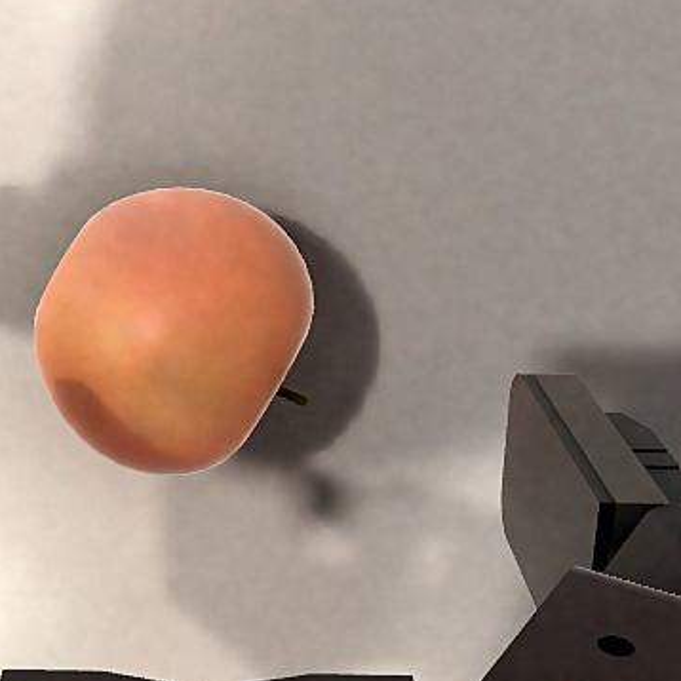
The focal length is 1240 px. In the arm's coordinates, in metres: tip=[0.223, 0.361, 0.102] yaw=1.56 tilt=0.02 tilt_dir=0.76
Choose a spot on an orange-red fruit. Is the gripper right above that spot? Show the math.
Orange-red fruit: at (170, 354)
Spot straight below the gripper: (216, 364)
Gap right in the image: about -0.007 m
Gap up in the image: about 0.002 m
Image right, in the arm's axes = (cos(yaw), sin(yaw)) = (cos(1.56), sin(1.56)) = (0.011, 1.000)
Image up, in the arm's axes = (-sin(yaw), cos(yaw)) = (-1.000, 0.011)
Move = gap right * image right + gap up * image up = -0.007 * (0.011, 1.000) + 0.002 * (-1.000, 0.011) = (-0.002, -0.007) m
Target = tip + move = (0.223, 0.361) + (-0.002, -0.007) = (0.221, 0.354) m
Distance to move = sqrt((-0.002)^2 + (-0.007)^2) = 0.007 m
Lined up (within 0.02 m)? 0.007 < 0.02, so yes
